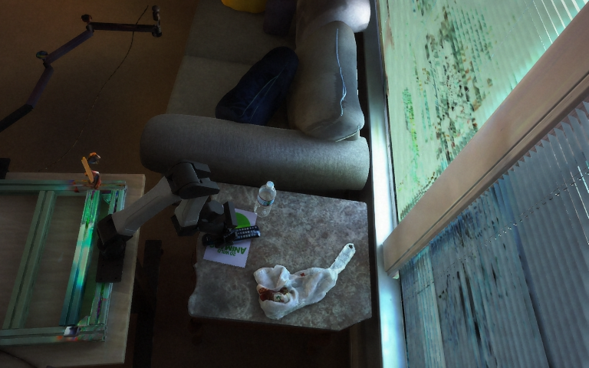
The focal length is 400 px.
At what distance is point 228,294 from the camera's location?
139.1cm

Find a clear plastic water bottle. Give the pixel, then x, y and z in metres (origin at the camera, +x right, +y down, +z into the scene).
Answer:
(260,211), at (-0.130, 0.104, 1.519)

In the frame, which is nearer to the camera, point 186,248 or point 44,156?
point 186,248

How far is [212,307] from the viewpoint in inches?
53.50

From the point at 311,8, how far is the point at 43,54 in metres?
1.292

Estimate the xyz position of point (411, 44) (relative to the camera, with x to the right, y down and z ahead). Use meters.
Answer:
(0.509, -0.610, 1.737)

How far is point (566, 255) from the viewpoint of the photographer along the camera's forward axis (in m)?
0.726

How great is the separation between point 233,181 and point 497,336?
1.059 metres

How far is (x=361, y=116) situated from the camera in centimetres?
156.2

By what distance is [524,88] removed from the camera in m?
0.887

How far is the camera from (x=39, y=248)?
3.863ft

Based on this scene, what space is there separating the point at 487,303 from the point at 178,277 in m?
1.458

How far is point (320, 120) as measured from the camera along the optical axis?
155.4cm

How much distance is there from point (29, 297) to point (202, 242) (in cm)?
54.1

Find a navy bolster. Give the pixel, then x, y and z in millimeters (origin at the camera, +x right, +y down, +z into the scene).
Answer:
[258,106], at (-154, -325, 1681)

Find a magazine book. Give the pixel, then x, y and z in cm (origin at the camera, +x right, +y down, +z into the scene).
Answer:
(225, 255), at (-25.1, 26.2, 145.7)

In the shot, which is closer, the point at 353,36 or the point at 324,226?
the point at 324,226

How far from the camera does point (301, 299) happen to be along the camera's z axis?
136.9cm

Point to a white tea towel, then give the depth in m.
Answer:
(277, 303), 1.319 m

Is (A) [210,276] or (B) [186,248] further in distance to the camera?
(B) [186,248]

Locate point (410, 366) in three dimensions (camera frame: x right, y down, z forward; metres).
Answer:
(0.371, 0.581, 1.272)
